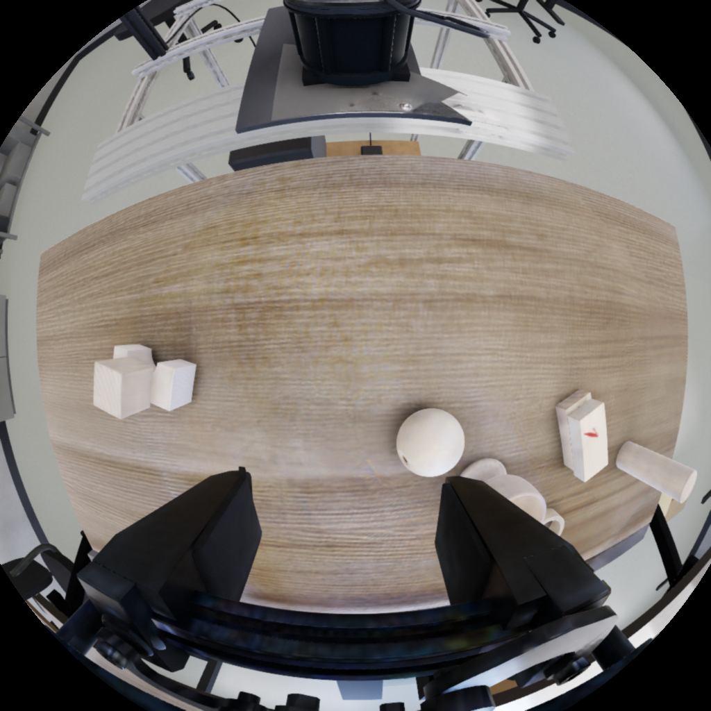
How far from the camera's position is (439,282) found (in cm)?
17.7

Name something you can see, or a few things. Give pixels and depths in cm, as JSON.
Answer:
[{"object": "light wooden cube", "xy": [114, 376], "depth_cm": 12.1}, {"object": "flat wooden block", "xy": [592, 447], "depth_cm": 15.4}, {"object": "light wooden cylinder", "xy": [638, 462], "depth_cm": 15.6}, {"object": "light wooden ball", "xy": [436, 444], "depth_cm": 14.4}]

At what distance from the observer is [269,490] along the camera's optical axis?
0.190 metres

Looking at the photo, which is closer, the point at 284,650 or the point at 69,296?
the point at 284,650

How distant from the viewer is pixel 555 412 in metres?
0.183

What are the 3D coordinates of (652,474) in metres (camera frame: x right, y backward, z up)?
(0.261, -0.134, -0.105)

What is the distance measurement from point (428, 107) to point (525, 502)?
295mm

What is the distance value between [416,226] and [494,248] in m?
0.058

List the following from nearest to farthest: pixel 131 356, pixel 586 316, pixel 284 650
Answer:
pixel 284 650 < pixel 131 356 < pixel 586 316

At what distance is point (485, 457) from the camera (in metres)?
0.186

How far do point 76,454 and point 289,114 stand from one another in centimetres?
39.7

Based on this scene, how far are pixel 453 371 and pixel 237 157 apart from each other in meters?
0.521

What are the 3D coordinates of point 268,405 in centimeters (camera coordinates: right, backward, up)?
(-5.9, -18.5, -3.4)

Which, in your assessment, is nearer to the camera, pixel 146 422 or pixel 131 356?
pixel 131 356

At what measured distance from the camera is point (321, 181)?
0.173 m

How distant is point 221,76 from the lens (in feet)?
1.157

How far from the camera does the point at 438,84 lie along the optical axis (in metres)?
0.152

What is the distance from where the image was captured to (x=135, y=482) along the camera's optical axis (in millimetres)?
193
